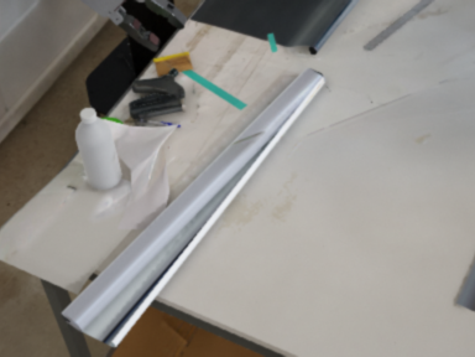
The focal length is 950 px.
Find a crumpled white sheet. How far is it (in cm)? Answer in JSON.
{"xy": [46, 248], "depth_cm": 224.4}
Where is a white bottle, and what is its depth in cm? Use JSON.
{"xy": [98, 136], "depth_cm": 221.8}
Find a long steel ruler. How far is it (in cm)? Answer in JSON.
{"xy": [374, 44], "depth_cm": 257.9}
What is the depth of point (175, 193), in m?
2.311
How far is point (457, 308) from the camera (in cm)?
201.1
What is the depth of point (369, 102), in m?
2.439
